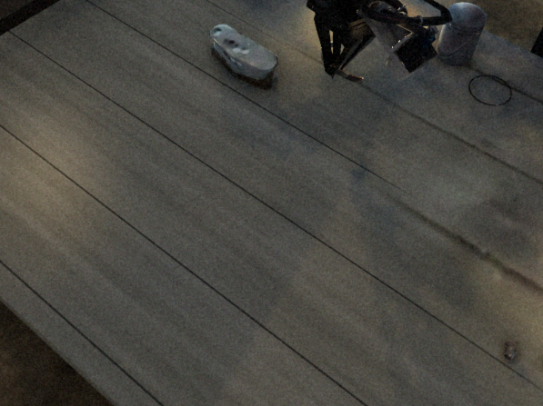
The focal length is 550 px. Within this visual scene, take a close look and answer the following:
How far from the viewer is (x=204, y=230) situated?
2.075 ft

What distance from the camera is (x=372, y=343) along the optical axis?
555 millimetres

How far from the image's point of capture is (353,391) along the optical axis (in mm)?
529

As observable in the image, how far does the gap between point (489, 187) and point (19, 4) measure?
0.71m

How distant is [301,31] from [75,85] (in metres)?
0.33

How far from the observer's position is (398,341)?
55.6cm

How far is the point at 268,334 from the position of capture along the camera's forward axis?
562mm

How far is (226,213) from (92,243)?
152mm

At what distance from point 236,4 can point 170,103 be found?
8.84 inches

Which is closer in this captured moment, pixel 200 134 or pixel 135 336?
pixel 135 336

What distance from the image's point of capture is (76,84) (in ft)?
2.50

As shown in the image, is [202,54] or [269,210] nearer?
[269,210]

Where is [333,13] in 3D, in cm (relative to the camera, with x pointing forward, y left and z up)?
(60.3, -6.8, 20.7)

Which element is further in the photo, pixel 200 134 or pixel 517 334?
pixel 200 134

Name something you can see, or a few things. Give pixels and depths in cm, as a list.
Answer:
- grey piston (451, 49): 76.1 cm
- elongated rounded block (225, 37): 76.5 cm

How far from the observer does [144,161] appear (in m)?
0.69

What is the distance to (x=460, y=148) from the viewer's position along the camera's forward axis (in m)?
0.70

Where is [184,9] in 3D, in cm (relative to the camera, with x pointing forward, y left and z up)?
(85.3, 13.2, 29.5)
